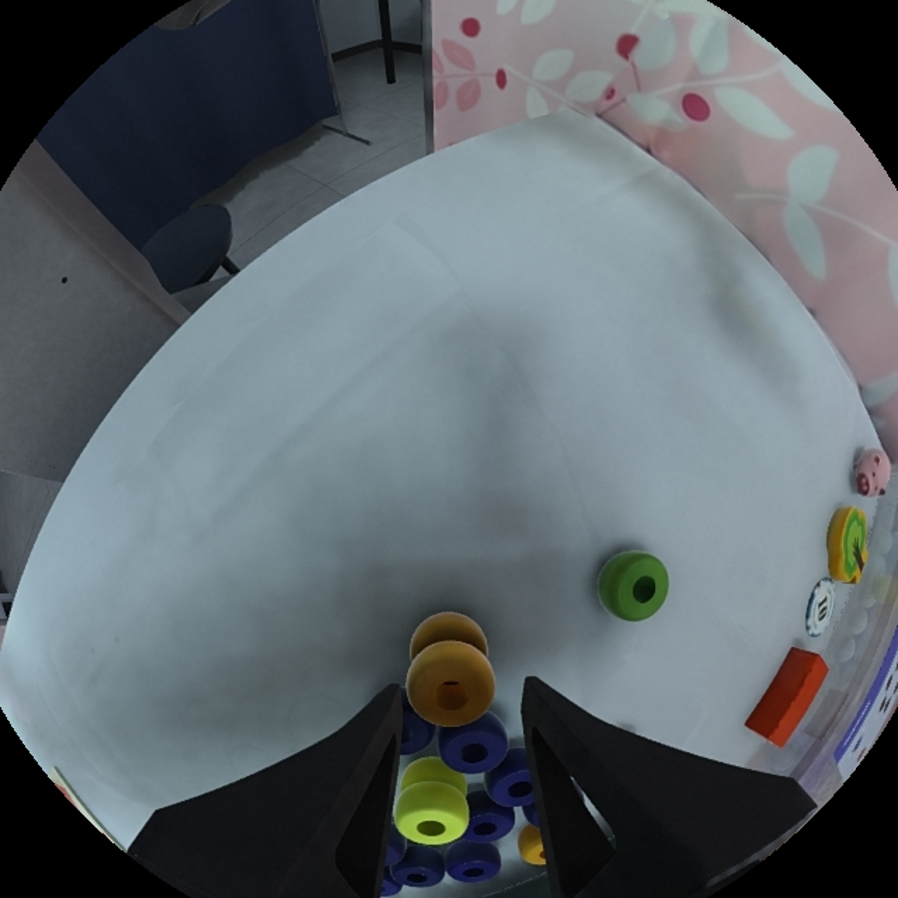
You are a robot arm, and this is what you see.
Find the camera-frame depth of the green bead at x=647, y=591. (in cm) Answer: 11.8 cm
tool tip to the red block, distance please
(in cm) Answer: 20.6 cm
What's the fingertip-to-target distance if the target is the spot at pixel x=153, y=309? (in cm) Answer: 28.8 cm
